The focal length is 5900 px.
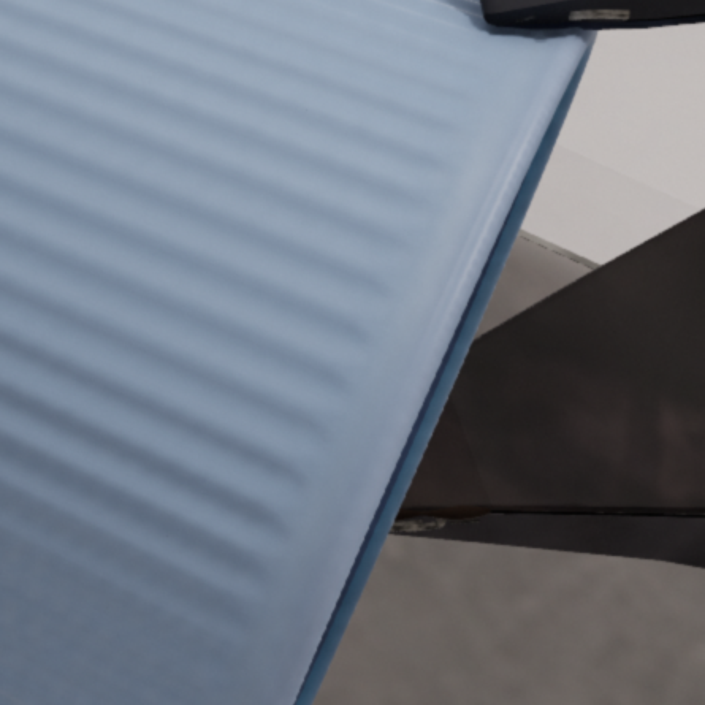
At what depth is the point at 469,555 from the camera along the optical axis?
2.566 ft

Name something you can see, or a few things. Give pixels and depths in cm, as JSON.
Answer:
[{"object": "blue cup", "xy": [198, 216], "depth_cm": 48.0}]

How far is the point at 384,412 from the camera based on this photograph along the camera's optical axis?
0.474 metres

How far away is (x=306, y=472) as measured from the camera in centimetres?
47.6

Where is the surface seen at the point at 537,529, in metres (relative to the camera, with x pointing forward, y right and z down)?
(0.583, 0.018, 0.018)

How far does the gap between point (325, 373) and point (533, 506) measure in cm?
10.6

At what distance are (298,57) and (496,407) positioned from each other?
101mm

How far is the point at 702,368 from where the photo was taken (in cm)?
59.4

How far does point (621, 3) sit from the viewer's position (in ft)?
1.639

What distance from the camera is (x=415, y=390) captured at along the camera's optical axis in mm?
474

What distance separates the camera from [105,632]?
48.4cm

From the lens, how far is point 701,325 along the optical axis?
597 mm

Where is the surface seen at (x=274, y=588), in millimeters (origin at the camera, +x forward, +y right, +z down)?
(477, -6, 19)
